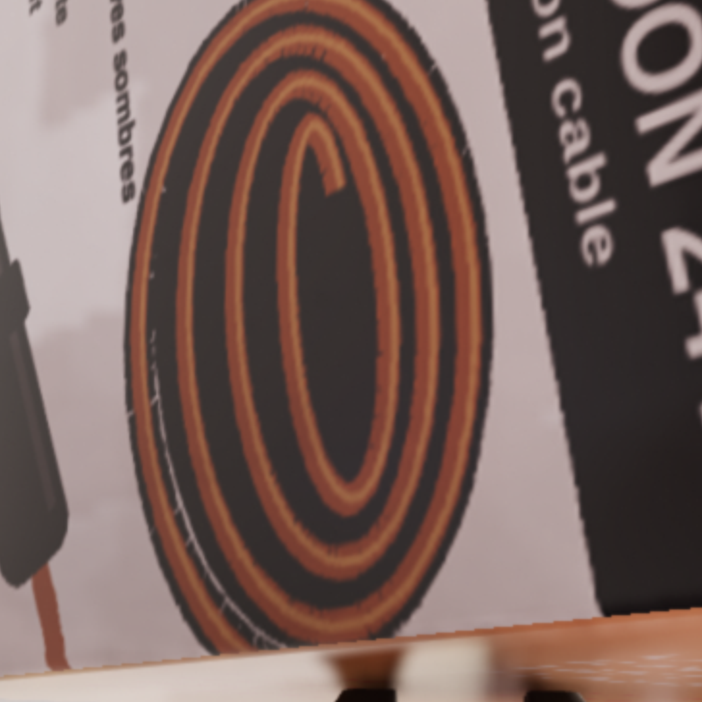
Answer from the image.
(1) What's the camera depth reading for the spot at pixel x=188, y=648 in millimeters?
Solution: 91 millimetres
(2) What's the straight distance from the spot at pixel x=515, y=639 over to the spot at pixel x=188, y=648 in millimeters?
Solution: 23 millimetres
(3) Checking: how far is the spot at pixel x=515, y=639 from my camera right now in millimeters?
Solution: 75 millimetres
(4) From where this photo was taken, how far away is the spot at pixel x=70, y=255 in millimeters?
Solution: 110 millimetres
